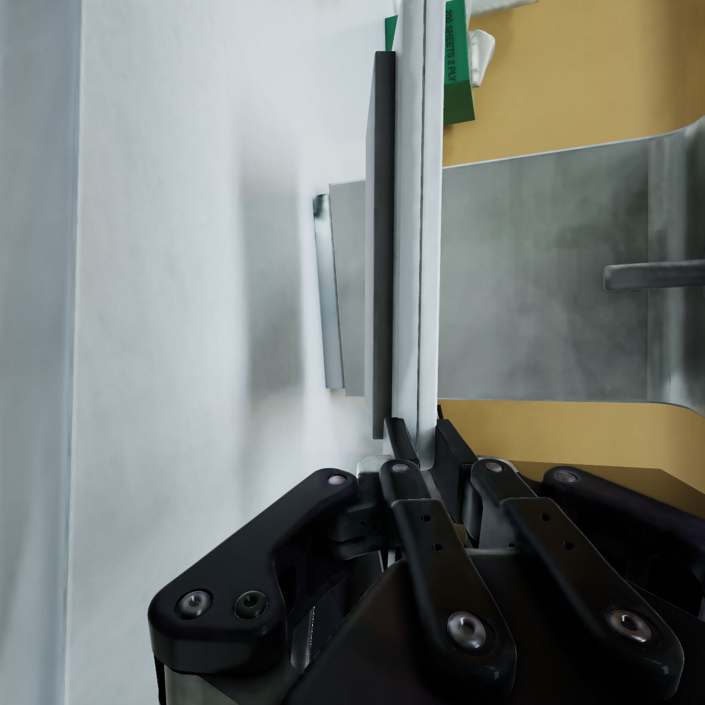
Q1. Could you tell me how far apart the point at (291, 683) and the grey rectangular slab near (401, 106) really are? Report lengths in cm. Number only.
A1. 16.5

Q2. Does the grey rectangular slab near (401, 106) or the point at (291, 683) sit farther from the camera?
A2. grey rectangular slab near (401, 106)

Q3. For this image, determine the depth of the point at (429, 374). Report lengths in cm. Number only.
A3. 15.6

Q4. I want to know how far the point at (79, 161) is from the camera. Report lengths in cm. Number only.
A4. 15.2

Q5. Give the depth of the point at (334, 608) relative to the camera. Report lengths in cm. Number only.
A5. 26.0

Q6. what is distance of the point at (492, 297) to the camera
Report lengths in cm. Number only.
A6. 31.5

Q7. For this photo, is the point at (531, 278) or the point at (587, 691) closer to the camera?
A7. point at (587, 691)

